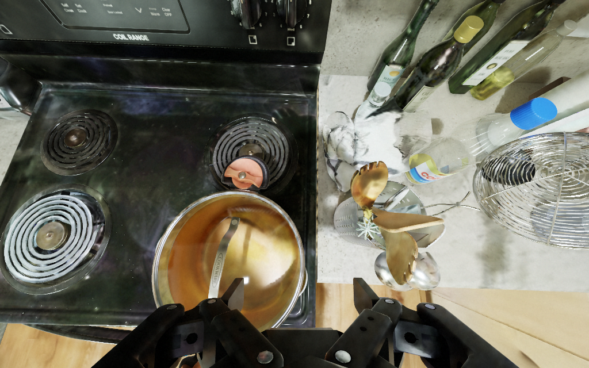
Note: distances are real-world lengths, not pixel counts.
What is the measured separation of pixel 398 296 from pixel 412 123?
121.0cm

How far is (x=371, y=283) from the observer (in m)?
0.460

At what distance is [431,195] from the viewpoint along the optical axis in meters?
0.511

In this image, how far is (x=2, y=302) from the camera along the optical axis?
0.398 m

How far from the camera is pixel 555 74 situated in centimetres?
57.2

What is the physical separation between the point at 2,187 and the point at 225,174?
601 mm

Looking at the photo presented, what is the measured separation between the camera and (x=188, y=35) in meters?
0.360

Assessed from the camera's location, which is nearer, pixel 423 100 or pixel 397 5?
pixel 397 5

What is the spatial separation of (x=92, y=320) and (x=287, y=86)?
2.212 feet

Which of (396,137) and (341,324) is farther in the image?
(341,324)

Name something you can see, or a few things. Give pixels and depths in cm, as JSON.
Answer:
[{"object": "dark green oil bottle", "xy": [478, 66], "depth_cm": 50.1}, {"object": "flat wooden spatula", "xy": [404, 219], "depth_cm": 24.1}, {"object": "wooden slotted spoon", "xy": [364, 195], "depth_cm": 31.0}, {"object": "pot", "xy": [240, 167], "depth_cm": 31.5}, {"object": "blue bottle cap", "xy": [533, 116], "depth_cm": 26.2}]

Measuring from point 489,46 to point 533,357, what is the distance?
0.967 metres

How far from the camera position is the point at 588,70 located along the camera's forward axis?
0.373m

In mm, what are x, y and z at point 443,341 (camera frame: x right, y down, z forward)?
(72, 76, 91)

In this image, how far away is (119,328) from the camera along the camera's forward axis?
1170 mm

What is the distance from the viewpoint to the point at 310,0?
1.020ft

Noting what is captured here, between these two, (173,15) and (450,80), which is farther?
(450,80)

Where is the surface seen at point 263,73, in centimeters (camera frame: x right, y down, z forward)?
(-7.7, -27.1, 46.2)
